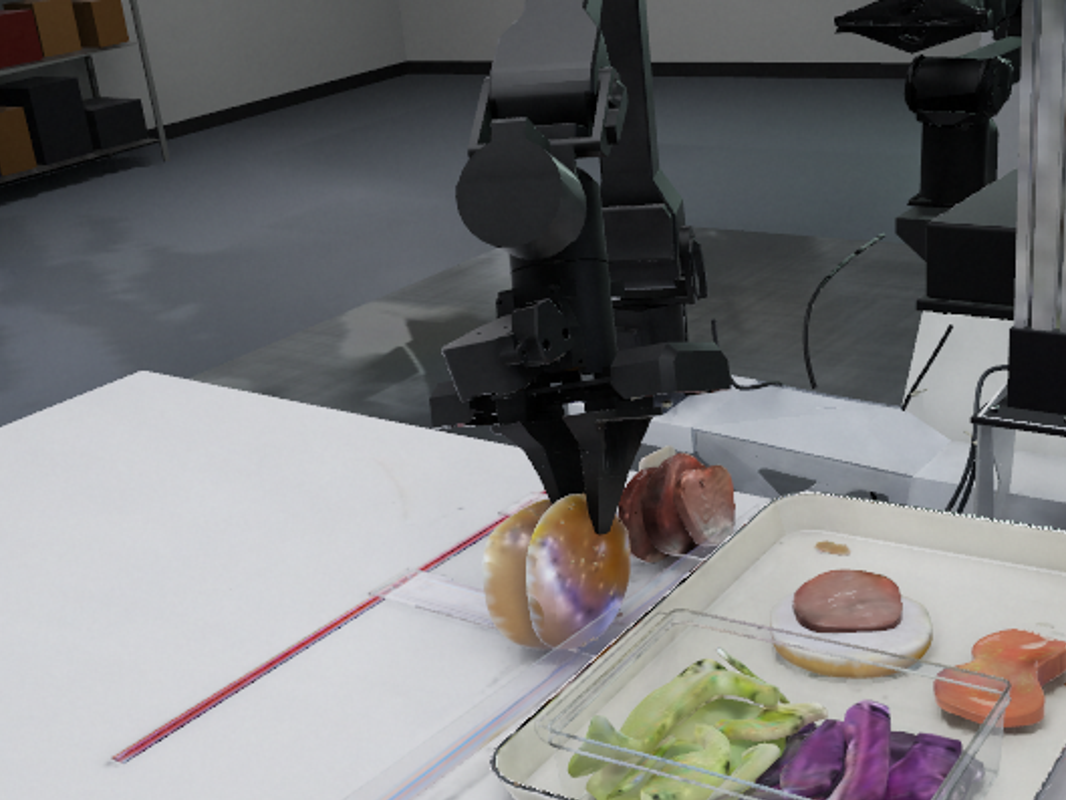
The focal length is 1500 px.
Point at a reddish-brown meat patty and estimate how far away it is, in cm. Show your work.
Location: (839, 589)
Opposite edges: (792, 600), (902, 600)
Size in the image = 902 - 792 = 110 px
Actual size ≈ 6.3 cm
Distance from the camera = focal length · actual size / size in the image = 1500 · 6.3 / 110 = 85.9 cm
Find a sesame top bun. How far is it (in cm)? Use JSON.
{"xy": [575, 563], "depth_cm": 85.6}
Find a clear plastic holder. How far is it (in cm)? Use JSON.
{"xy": [1060, 786], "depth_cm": 69.5}
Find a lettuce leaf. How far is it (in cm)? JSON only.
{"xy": [678, 692], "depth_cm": 77.8}
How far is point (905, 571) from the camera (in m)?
0.942
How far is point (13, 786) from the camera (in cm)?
82.6
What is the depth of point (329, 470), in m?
1.201
